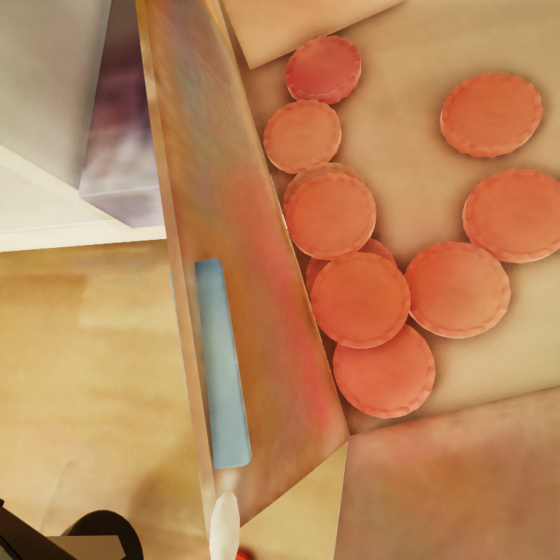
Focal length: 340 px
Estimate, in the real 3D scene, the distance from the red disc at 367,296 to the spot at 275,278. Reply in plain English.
Approximately 3.3 cm.
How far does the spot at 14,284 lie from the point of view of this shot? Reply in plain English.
Maybe 40.4 cm.
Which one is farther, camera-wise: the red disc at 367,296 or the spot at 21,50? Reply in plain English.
I'd go with the spot at 21,50.
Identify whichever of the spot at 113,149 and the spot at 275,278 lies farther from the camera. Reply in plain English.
That would be the spot at 113,149.
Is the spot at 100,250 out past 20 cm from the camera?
Yes
